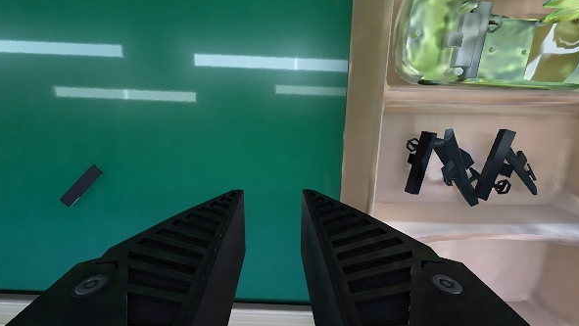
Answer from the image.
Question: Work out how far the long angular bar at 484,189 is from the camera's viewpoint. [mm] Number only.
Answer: 156

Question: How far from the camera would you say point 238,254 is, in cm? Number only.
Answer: 7.9

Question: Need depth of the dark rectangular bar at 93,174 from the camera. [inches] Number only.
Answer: 6.3

